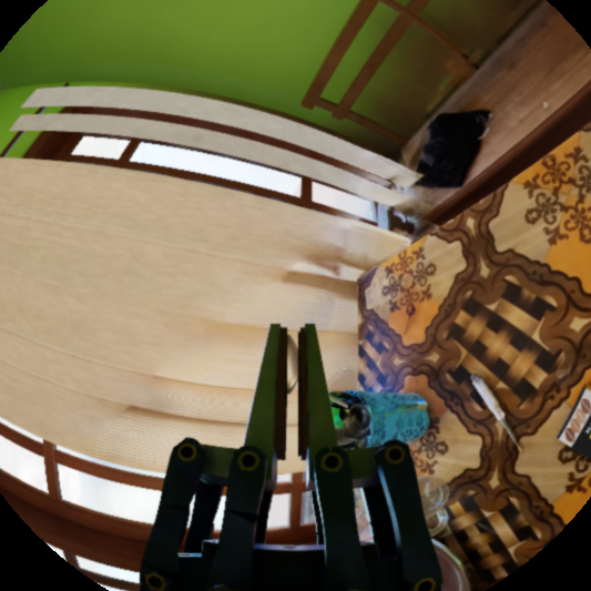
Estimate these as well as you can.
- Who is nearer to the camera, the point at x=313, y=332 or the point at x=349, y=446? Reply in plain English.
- The point at x=313, y=332 is nearer.
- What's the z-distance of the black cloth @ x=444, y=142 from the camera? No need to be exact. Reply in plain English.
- I'd estimate 0.69m.
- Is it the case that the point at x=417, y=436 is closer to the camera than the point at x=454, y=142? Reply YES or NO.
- YES
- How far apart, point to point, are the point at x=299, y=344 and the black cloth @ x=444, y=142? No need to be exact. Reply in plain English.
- Around 0.98m, point to point.
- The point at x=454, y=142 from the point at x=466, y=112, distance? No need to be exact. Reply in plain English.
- Somewhere around 0.14m.
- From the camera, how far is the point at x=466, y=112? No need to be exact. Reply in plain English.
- It's about 0.60m away.
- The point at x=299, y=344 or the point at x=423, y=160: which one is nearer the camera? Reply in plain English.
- the point at x=299, y=344
